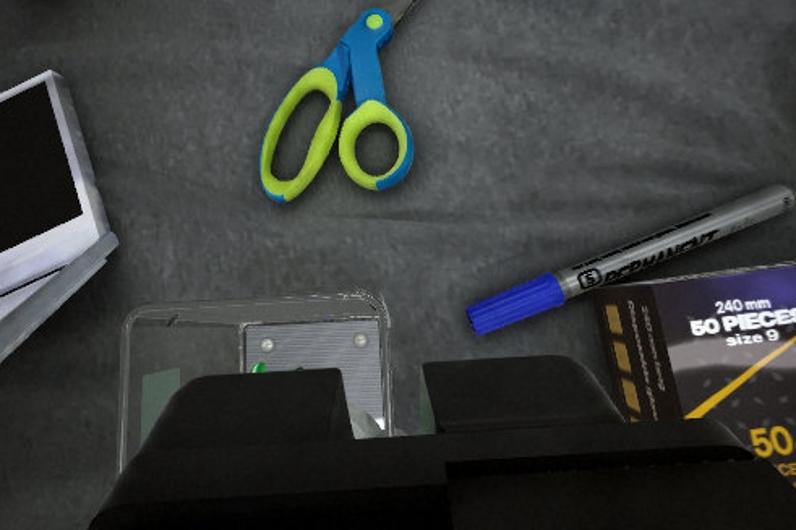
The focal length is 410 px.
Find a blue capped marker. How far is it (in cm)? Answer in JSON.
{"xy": [717, 224], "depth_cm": 19.5}
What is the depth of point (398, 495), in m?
0.04
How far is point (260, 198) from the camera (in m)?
0.24
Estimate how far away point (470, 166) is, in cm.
22.8
